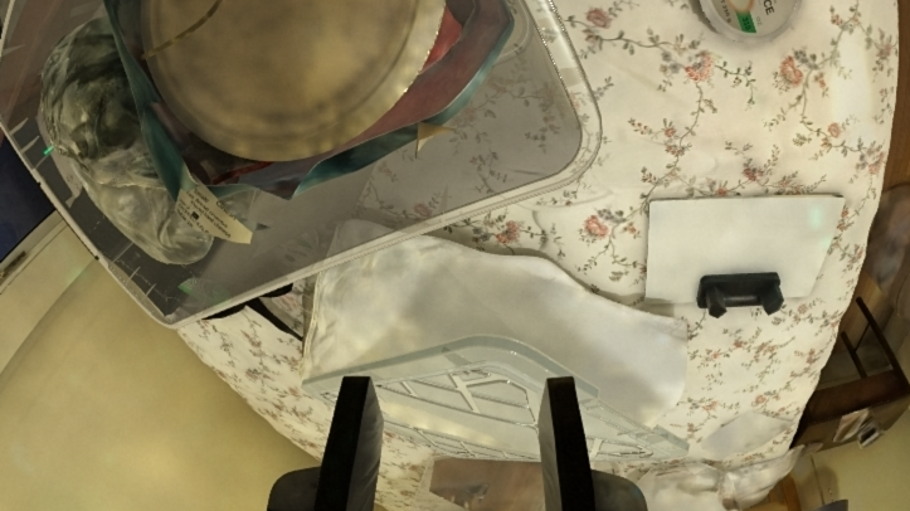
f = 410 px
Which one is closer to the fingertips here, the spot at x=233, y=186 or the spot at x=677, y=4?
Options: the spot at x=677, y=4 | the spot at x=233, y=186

the spot at x=233, y=186

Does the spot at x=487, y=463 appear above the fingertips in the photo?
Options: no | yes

no

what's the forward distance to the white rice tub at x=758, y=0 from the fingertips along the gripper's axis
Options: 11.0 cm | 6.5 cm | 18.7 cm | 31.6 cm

31.6 cm

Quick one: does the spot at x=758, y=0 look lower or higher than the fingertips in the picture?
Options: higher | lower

higher

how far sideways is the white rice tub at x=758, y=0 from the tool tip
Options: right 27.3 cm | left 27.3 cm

right 27.3 cm

